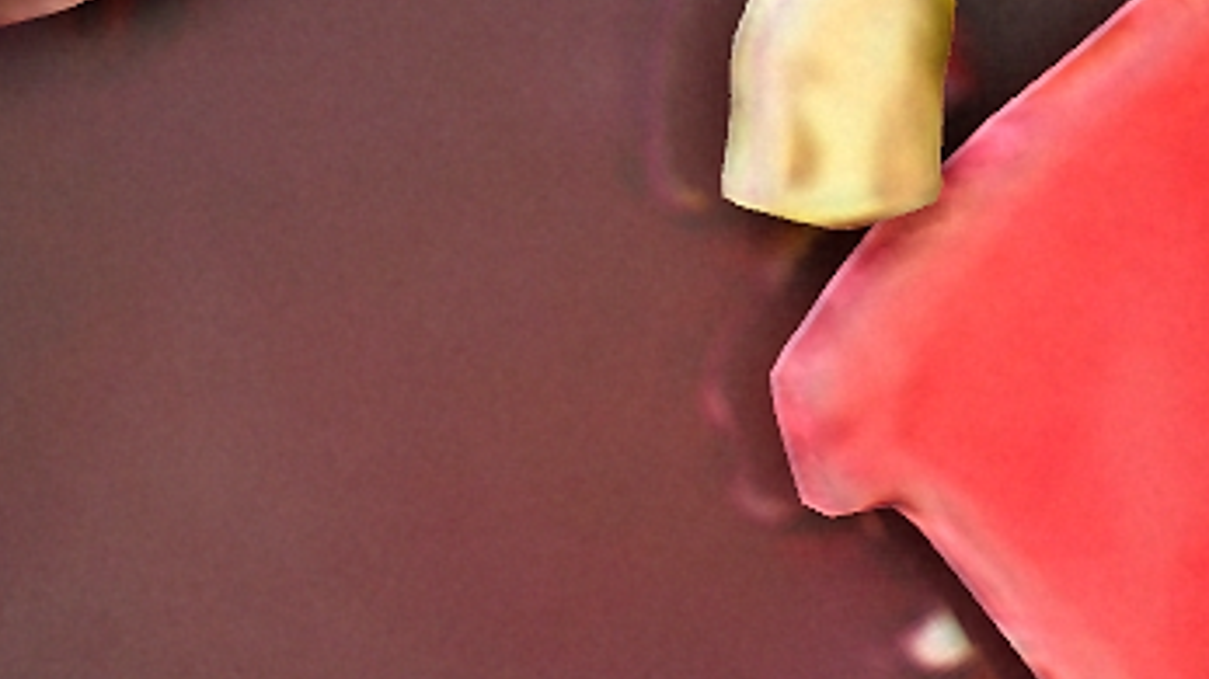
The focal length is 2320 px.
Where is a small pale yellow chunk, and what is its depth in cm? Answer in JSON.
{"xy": [810, 29], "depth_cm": 15.9}
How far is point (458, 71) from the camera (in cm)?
16.6
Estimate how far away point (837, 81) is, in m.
0.159
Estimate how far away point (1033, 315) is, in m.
0.161
